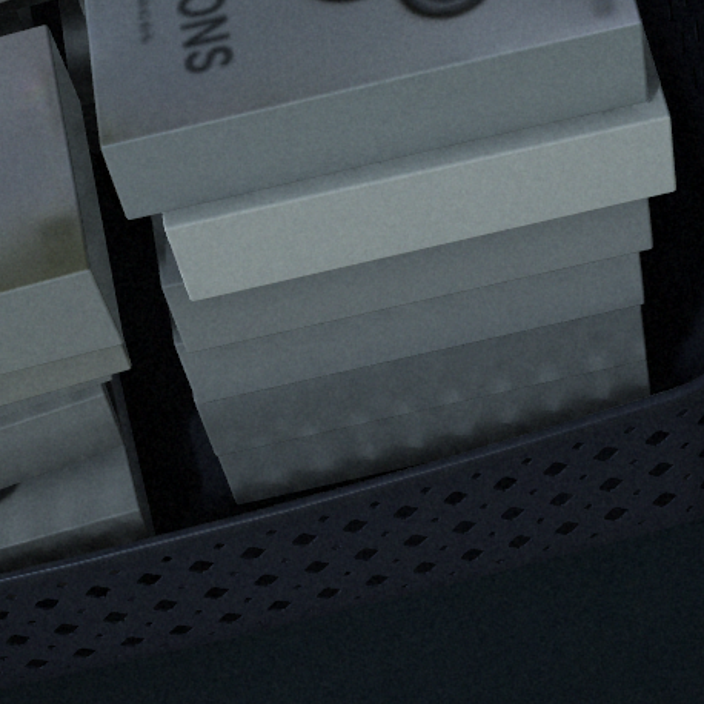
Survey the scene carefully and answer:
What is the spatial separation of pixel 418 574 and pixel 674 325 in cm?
10.2

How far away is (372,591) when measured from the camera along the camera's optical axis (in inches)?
24.58

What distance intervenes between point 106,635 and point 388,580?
70 mm

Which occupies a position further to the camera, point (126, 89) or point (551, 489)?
point (551, 489)

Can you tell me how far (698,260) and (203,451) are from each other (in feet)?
0.462

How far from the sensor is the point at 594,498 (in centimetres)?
60.6

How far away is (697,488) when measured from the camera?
2.018 feet

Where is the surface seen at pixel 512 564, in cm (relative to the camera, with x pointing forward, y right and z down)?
(63.0, 4.0, 5.3)

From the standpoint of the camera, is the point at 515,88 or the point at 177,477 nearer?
the point at 515,88

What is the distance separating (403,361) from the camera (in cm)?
61.2

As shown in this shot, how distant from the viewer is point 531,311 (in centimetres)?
60.0

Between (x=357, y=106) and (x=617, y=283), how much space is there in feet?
0.338

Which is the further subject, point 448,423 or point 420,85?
point 448,423

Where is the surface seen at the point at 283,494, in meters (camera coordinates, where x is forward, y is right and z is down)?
(0.655, -0.018, 0.037)

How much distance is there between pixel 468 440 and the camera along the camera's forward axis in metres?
0.648

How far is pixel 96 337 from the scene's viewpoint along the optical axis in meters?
0.552

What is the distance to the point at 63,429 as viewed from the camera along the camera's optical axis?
622 millimetres
